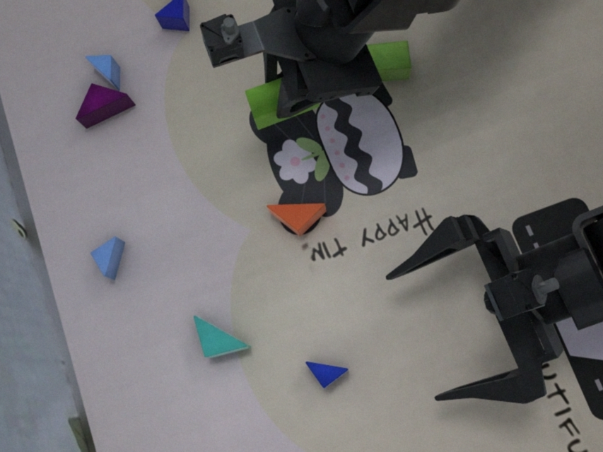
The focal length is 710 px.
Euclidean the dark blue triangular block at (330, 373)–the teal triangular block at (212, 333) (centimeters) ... 11.0
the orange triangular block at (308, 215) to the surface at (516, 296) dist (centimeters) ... 24.1
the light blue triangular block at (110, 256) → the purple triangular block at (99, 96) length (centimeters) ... 15.9
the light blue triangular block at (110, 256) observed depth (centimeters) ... 65.1
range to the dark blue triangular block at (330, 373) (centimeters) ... 61.3
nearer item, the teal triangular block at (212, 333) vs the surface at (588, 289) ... surface at (588, 289)
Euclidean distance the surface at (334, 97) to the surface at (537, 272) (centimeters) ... 21.3
